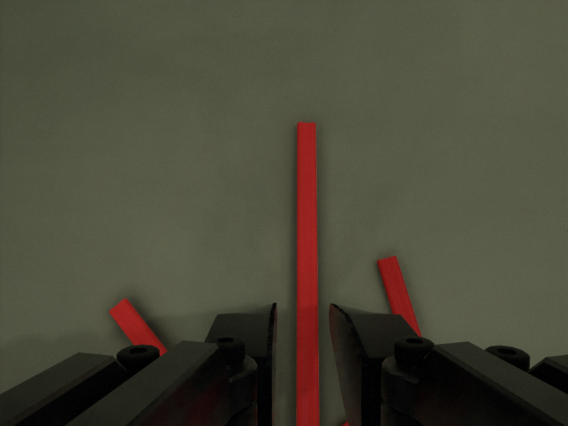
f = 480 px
Input: Please report the distance between the lens and the red stirrer at pixel (303, 268). I need it in mm.
Output: 149 mm
Input: Which has the larger depth value, the surface at (314, 177) or the surface at (399, 343)?
Output: the surface at (314, 177)
Input: Tell me the distance from the camera to the surface at (314, 283). I need it in mm.
Output: 147 mm
Input: which is nearer, the surface at (418, 328) or the surface at (57, 371)
Output: the surface at (57, 371)
Input: Is the surface at (386, 383) nearer the camera than the surface at (52, 396) is?
Output: no
Input: Compute the norm of the vector from the surface at (386, 383) to the surface at (399, 343). I need it in mm.
Output: 6 mm
